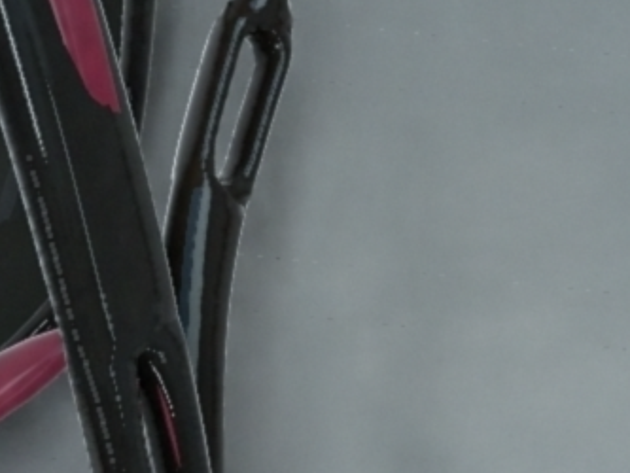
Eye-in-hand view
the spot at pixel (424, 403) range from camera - 6.3 in.
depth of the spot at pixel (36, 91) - 3.9 in.
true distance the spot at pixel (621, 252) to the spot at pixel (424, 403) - 1.0 in.
